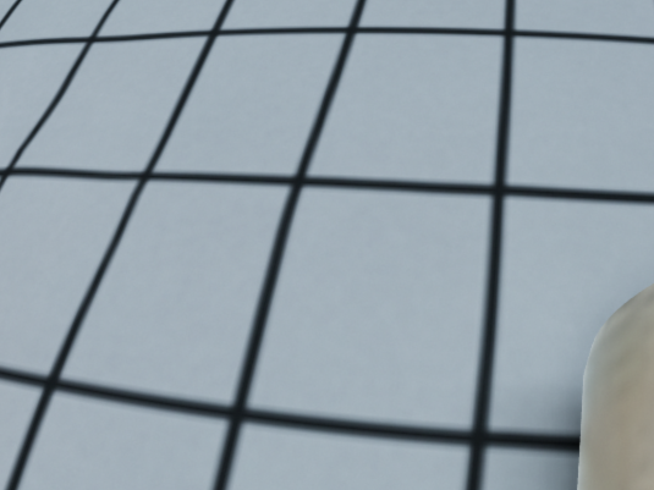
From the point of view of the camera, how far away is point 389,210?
12.3 cm

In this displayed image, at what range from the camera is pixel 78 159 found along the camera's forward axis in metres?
0.14

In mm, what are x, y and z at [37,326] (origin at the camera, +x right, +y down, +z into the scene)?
(-53, 15, 121)

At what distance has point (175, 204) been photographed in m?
0.13

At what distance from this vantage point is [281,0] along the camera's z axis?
6.62 inches

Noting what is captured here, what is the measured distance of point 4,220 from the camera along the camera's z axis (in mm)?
139

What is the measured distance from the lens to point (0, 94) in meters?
0.17

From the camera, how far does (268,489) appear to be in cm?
9.7

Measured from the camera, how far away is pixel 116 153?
0.14 metres

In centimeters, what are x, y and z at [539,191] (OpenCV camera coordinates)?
(3.8, -0.9, 12.0)

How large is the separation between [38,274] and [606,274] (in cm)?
10.3

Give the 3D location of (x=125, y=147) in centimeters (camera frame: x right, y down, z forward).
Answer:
(-4.3, -2.0, 14.5)

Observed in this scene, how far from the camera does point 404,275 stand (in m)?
0.12
